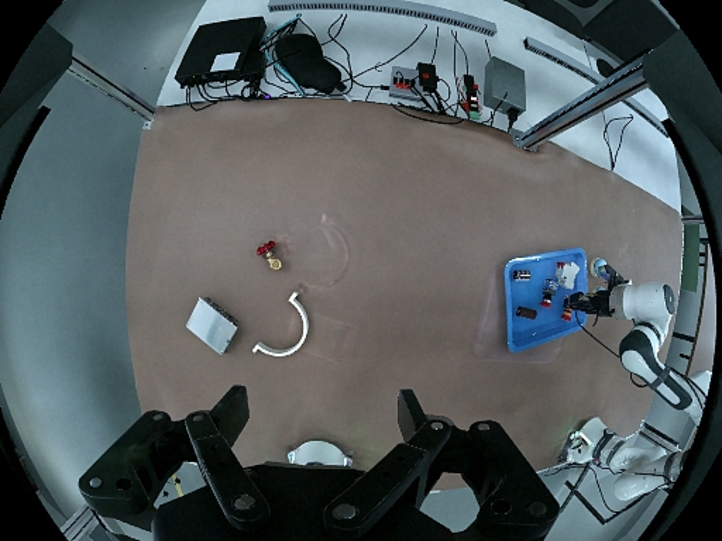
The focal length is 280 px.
Operator: Estimate the distance that separates the silver metal box at (206, 321) and the white curved bracket at (285, 352).
(A) 36 centimetres (B) 57 centimetres (C) 14 centimetres (D) 22 centimetres
Robot: (D) 22 centimetres
Operator: Checking: how far is the white curved bracket at (285, 352) from my camera right now?
(A) 32 centimetres (B) 65 centimetres (C) 16 centimetres
Robot: (B) 65 centimetres
Operator: Which has the larger distance to the camera, pixel (547, 443) or the silver metal box at (206, 321)?
(A) the silver metal box at (206, 321) (B) pixel (547, 443)
Robot: (B) pixel (547, 443)
Operator: Give me the depth of pixel (284, 176).
(A) 99 centimetres (B) 65 centimetres
Robot: (B) 65 centimetres
Operator: In this picture, how far from the camera is pixel (329, 190)?
(A) 360 centimetres (B) 66 centimetres (C) 116 centimetres (D) 205 centimetres
Robot: (B) 66 centimetres
Operator: So how far away from us is pixel (261, 233) in this picture?
(A) 66 centimetres (B) 43 centimetres
Robot: (A) 66 centimetres
Operator: How much distance lies between pixel (547, 443) and pixel (329, 190), point to point?
(A) 231 centimetres (B) 59 centimetres (C) 117 centimetres
Robot: (C) 117 centimetres
Operator: 90 centimetres — is pixel (502, 305) closer than that to the camera?
(A) Yes (B) No
Robot: (A) Yes
